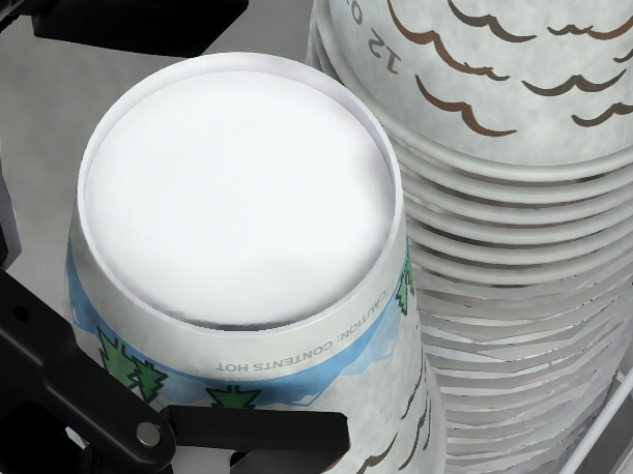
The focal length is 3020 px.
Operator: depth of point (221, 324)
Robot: 542 millimeters
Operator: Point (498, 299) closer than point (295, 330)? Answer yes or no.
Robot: no
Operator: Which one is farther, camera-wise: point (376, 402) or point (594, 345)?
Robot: point (594, 345)
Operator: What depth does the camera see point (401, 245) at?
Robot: 554 millimeters
